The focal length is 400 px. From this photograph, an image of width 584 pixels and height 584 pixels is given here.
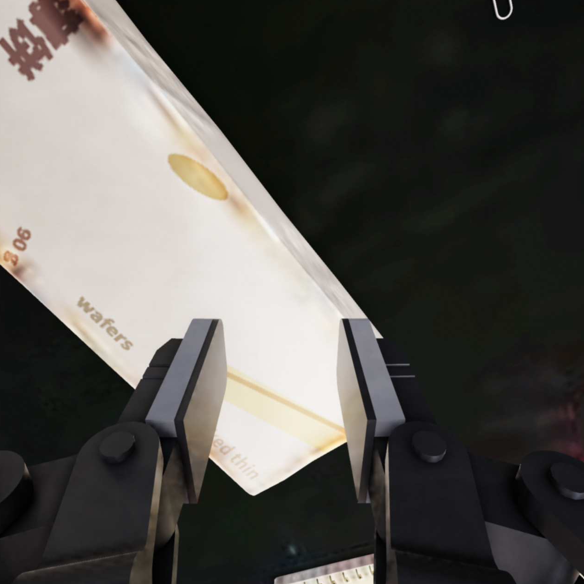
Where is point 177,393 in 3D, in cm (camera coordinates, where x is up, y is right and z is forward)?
(-1.9, -2.1, 7.5)

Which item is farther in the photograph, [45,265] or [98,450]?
[45,265]

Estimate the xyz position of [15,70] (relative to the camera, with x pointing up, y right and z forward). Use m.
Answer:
(0.068, -0.085, 0.124)

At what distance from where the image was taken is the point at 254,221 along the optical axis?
0.460 feet

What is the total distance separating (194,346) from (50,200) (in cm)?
9.0

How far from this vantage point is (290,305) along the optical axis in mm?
152

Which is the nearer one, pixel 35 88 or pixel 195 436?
pixel 195 436

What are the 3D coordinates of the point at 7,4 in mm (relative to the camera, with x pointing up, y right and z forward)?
(84, -83, 118)

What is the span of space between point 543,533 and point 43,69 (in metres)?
0.17

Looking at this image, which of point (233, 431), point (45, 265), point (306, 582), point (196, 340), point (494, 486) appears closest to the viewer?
point (494, 486)

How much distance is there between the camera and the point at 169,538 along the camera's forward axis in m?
0.07

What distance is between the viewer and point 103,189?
13.7cm

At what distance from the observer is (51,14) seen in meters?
0.12

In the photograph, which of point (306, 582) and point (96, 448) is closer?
point (96, 448)

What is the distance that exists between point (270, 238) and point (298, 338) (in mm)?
41

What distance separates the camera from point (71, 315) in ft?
0.51

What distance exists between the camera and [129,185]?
13.6 cm

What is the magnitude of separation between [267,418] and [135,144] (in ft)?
0.38

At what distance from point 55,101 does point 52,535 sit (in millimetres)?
127

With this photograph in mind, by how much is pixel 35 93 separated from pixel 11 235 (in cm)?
4.9

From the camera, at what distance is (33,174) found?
0.14 meters

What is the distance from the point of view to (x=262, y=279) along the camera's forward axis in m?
0.15

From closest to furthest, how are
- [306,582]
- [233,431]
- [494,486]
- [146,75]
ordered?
[494,486]
[146,75]
[233,431]
[306,582]
